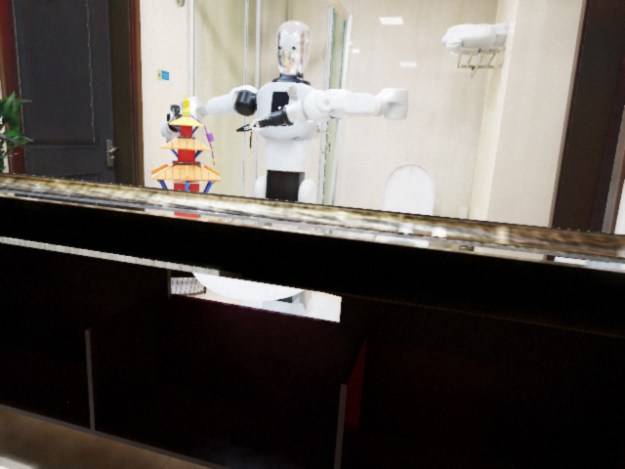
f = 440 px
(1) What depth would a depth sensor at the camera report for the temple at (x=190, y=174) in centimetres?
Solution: Approximately 151 cm.
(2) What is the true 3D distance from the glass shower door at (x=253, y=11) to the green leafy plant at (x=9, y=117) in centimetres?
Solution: Approximately 178 cm.
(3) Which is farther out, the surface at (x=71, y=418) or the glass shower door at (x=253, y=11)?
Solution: The glass shower door at (x=253, y=11).
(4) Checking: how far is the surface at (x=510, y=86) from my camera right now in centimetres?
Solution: Approximately 216 cm.
